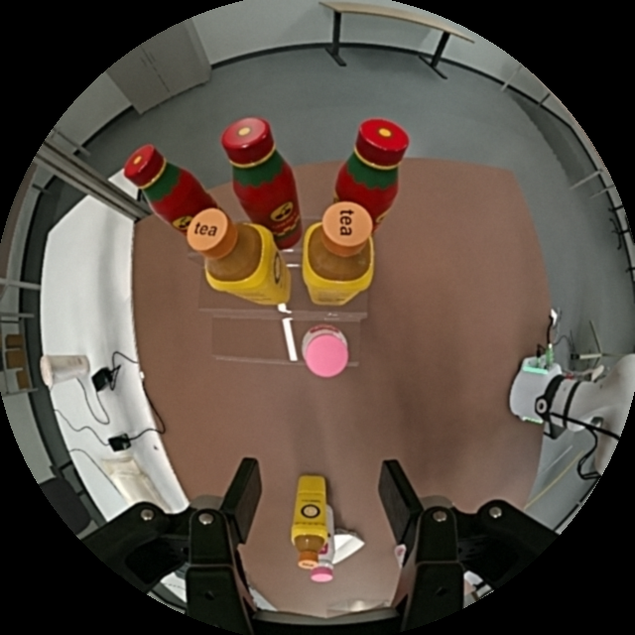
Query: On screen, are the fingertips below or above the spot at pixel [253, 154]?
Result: Below
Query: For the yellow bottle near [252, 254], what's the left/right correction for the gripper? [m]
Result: Left by 0.052 m
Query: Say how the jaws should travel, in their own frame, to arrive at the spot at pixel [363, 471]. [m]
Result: Right by 0.103 m, down by 0.272 m and forward by 0.330 m
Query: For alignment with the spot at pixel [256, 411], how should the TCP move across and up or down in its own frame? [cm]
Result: Left by 12.7 cm and down by 11.6 cm
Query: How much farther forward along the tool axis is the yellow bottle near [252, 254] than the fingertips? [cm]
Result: 7.3 cm
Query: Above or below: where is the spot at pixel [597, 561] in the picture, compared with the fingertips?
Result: Below
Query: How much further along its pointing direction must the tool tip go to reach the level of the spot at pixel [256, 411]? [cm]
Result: 33.6 cm
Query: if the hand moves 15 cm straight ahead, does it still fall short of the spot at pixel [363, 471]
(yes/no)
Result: Yes
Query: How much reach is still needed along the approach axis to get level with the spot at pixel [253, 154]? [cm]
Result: 2.7 cm
